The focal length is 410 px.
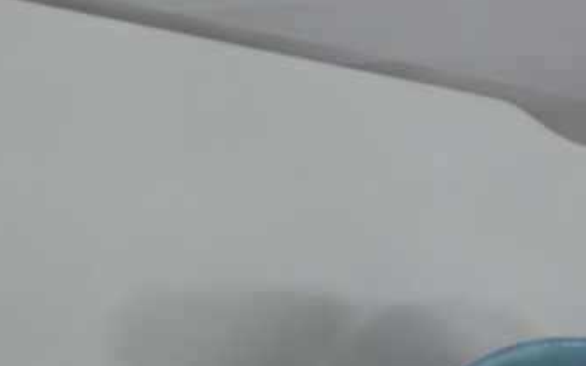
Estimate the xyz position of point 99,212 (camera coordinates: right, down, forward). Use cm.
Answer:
(-9.4, 1.9, 21.2)

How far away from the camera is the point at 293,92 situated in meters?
0.264

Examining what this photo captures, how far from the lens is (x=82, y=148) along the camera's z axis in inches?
9.06

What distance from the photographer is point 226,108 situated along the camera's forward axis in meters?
0.253

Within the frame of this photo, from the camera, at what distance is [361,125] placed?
25.6cm

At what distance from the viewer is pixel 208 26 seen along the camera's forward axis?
271mm

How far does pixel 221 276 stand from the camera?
0.200 m

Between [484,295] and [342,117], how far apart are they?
0.436 ft

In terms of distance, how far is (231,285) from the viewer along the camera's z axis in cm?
19.8

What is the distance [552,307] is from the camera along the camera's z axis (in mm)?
205

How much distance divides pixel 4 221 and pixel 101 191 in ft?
0.146

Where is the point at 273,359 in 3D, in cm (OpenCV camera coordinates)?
(-0.8, 8.5, 18.0)

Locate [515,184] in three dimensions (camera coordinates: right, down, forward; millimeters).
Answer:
(139, 4, 245)

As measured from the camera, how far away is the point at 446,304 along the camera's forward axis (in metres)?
0.202
